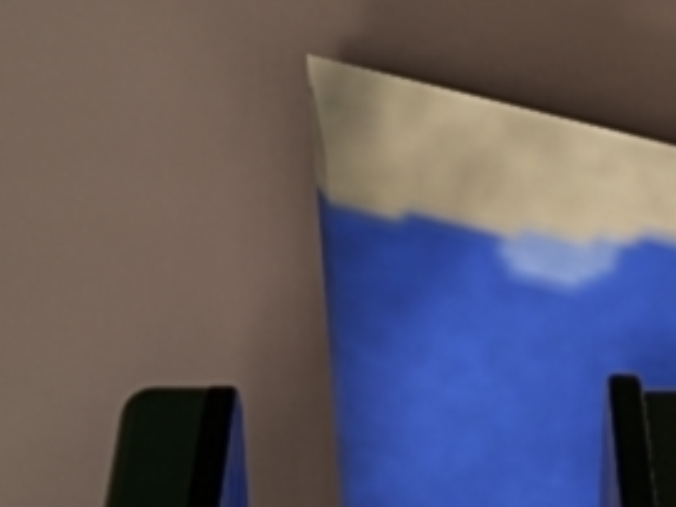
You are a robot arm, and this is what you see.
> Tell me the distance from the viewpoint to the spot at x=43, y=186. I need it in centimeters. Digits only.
16.9
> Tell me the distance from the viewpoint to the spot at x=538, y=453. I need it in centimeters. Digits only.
16.3
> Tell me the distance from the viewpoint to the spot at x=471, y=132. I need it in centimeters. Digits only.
15.2
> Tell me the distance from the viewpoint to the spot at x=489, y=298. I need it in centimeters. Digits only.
15.7
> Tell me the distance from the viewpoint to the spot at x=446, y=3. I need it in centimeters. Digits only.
15.6
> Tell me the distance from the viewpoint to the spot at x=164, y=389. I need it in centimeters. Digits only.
13.8
